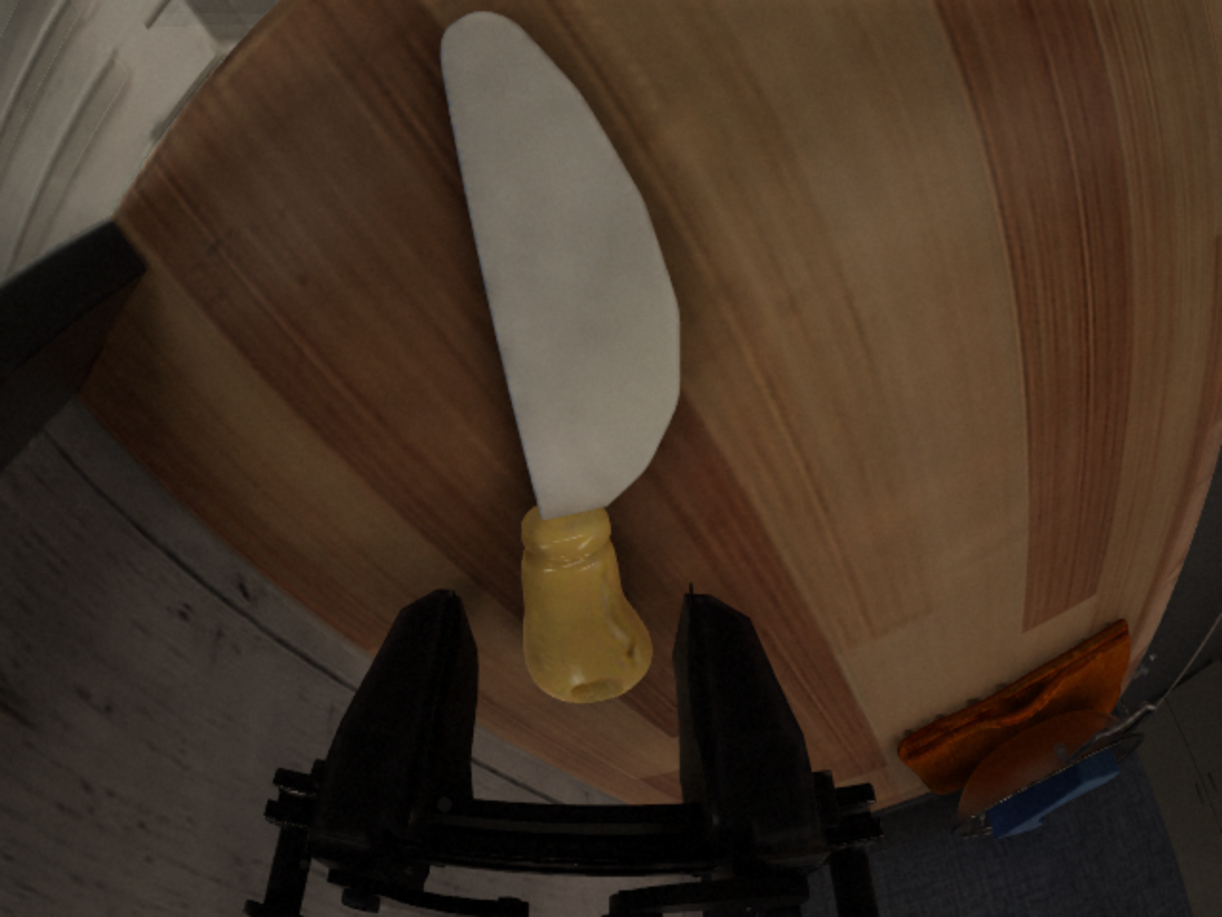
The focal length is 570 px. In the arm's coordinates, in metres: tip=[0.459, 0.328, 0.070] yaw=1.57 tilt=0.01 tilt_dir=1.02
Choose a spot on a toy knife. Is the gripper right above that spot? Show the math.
Toy knife: pixel (615, 379)
Where the gripper would land: (578, 577)
Error right in the image ≈ 0.007 m
Error up in the image ≈ 0.049 m
Image right, in the arm's axes = (cos(yaw), sin(yaw)) = (cos(1.57), sin(1.57)) = (0.001, 1.000)
Image up, in the arm's axes = (-sin(yaw), cos(yaw)) = (-1.000, 0.001)
Move = error right * image right + error up * image up = 0.007 * (0.001, 1.000) + 0.049 * (-1.000, 0.001) = (-0.049, 0.007) m
Target = tip + move = (0.459, 0.328) + (-0.049, 0.007) = (0.410, 0.335) m
Distance to move = sqrt((-0.049)^2 + 0.007^2) = 0.049 m
Lined up (within 0.02 m)? 0.049 >= 0.02, so no
